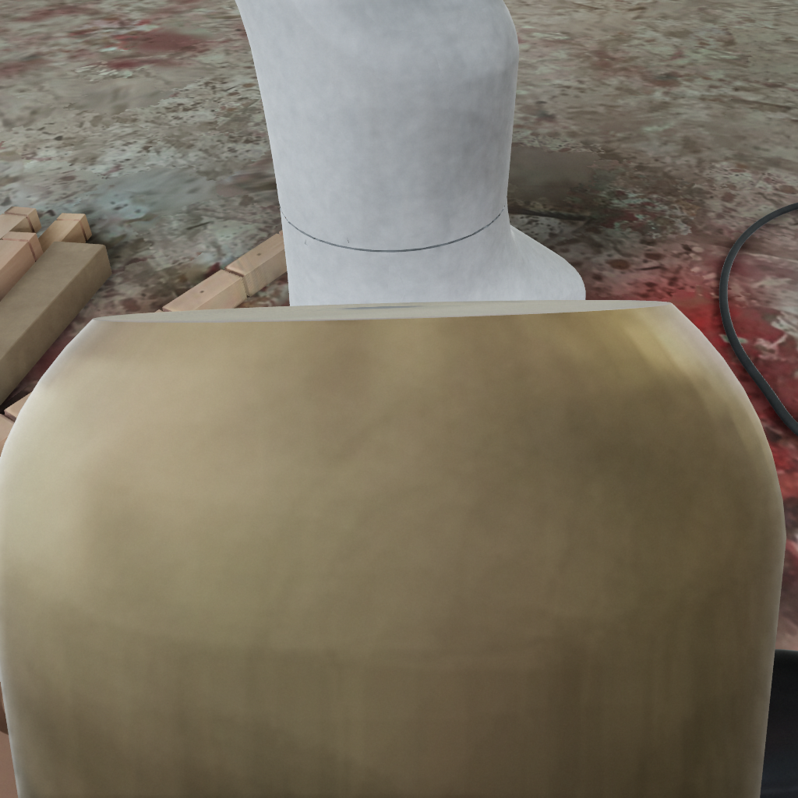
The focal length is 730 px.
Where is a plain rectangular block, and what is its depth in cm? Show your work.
Location: (58, 290)
Opposite edges: (10, 290), (61, 332)
Span in pixels = sqrt((61 - 10)**2 + (332 - 290)**2) = 66 px
True span ~ 4.8 cm
Depth = focal length * true span / span in pixels = 730 * 4.8 / 66 = 53.1 cm
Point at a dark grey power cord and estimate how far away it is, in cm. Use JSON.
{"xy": [760, 380], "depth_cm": 46.8}
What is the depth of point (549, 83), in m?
0.895
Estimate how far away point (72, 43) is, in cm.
105.4
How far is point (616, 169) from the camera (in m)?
0.714
